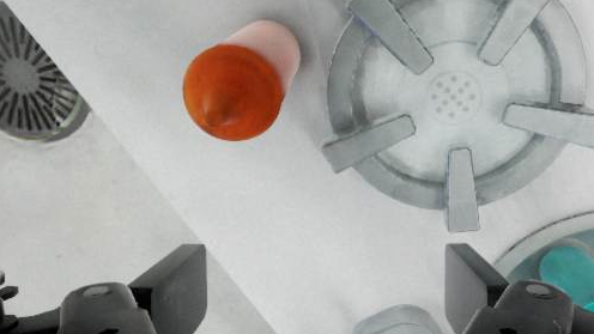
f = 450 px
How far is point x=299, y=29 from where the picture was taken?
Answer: 9.1 inches
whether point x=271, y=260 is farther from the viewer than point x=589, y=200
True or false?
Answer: true
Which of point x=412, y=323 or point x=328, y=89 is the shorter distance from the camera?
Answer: point x=328, y=89
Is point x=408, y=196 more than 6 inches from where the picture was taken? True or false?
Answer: true
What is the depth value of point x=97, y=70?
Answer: 10.2 inches
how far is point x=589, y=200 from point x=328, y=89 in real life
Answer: 6.4 inches
